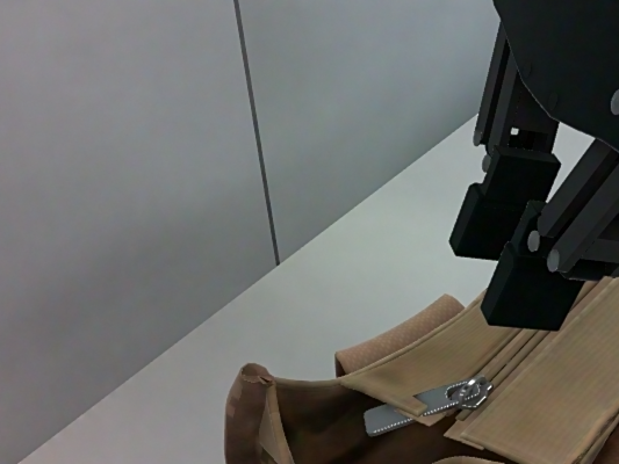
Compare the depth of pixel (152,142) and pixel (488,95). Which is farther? pixel (152,142)
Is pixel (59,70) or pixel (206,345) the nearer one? pixel (59,70)
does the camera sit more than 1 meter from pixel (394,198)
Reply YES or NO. NO
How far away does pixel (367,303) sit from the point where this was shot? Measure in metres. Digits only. 0.588
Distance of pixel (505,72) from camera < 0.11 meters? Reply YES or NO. NO
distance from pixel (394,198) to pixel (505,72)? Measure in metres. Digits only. 0.460
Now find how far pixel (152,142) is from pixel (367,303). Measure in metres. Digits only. 0.177
